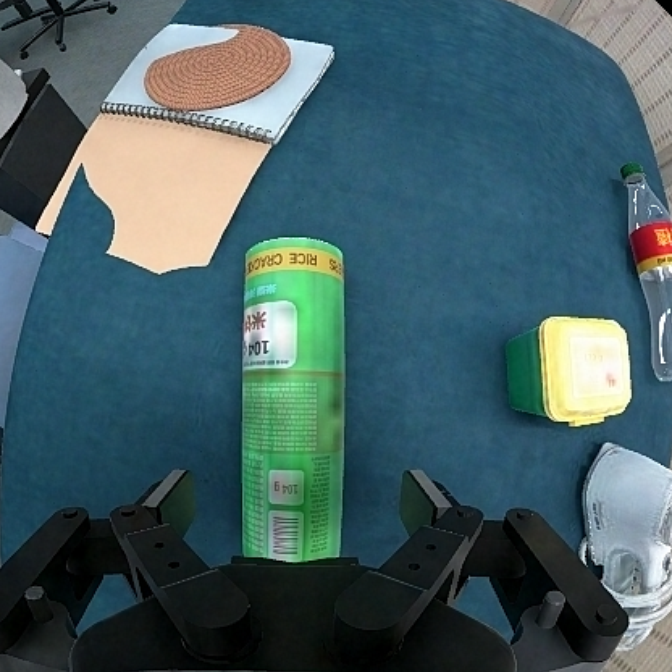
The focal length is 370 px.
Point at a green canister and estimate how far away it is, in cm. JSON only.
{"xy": [291, 446], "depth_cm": 20.1}
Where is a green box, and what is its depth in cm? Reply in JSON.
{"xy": [520, 361], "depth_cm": 23.4}
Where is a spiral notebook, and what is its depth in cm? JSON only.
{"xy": [157, 193], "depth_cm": 27.5}
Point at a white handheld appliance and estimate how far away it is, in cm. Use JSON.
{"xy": [619, 527], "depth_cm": 20.0}
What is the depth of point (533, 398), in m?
0.216
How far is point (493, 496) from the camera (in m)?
0.256
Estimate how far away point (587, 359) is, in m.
0.185
